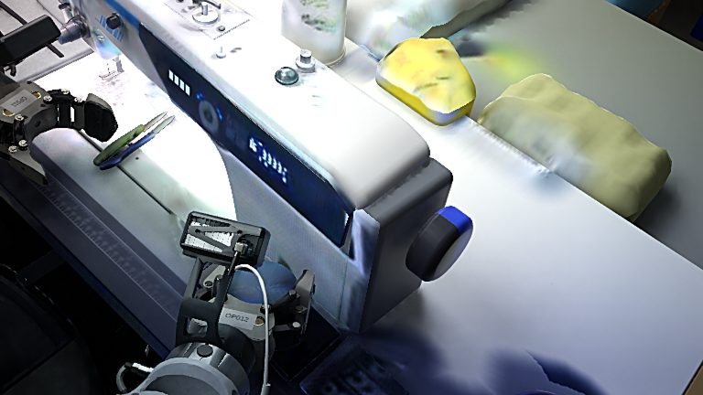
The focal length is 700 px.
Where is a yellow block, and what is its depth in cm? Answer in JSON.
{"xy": [446, 94], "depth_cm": 95.6}
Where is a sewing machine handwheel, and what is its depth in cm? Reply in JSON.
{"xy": [446, 241], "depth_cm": 62.0}
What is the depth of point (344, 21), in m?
1.01
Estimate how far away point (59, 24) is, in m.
1.01
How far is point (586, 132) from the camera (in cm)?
96.9
